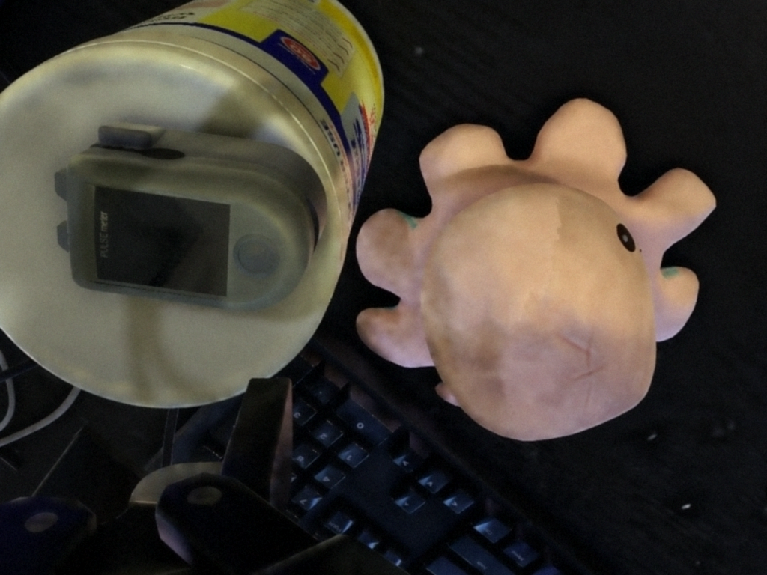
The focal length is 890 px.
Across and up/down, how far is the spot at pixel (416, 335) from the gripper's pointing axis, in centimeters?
0.6 to the left and 9.0 down
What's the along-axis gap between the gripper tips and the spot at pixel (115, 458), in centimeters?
22.5
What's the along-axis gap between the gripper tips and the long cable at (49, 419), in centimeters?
32.3
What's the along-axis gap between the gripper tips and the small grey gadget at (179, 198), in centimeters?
4.3
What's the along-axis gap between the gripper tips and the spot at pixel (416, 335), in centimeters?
26.1
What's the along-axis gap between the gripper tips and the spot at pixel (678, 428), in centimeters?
29.3
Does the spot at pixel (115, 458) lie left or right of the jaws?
left
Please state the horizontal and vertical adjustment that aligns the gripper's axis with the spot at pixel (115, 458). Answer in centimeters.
15.1 to the left and 13.8 down
